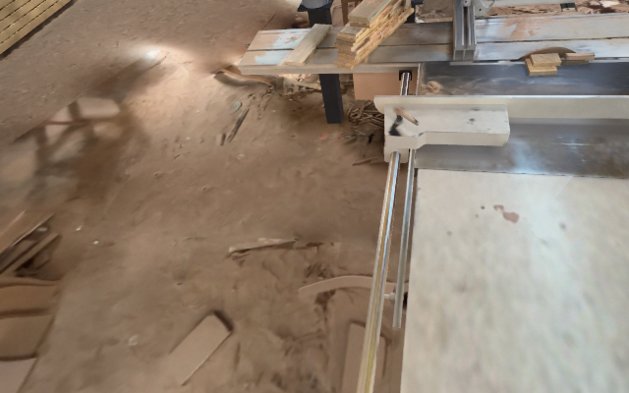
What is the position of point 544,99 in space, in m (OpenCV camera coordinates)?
(0.795, -0.334, 1.293)

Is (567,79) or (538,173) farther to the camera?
(567,79)

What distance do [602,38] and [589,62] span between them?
198mm

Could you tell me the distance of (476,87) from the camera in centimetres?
151.2

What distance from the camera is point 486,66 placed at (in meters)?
1.59

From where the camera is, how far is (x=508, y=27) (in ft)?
5.73

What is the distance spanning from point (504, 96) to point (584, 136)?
28.7 cm

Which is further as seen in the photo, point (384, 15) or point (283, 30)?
point (283, 30)

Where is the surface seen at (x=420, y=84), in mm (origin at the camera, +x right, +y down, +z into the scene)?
(447, -472, 1586)

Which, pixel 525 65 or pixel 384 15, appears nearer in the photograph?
pixel 525 65

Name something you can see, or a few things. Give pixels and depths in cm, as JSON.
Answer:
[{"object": "pale plank", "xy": [315, 37], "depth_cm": 194.5}, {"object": "wooden plank", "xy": [366, 11], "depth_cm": 165.0}]

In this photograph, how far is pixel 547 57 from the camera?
1506 millimetres

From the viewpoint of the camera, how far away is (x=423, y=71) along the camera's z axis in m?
1.64

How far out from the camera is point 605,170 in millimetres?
1163

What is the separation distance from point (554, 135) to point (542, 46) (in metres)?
0.56

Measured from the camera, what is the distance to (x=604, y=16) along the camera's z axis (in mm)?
1675

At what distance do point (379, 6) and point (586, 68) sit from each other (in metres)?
0.87

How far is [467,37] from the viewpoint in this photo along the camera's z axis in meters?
1.65
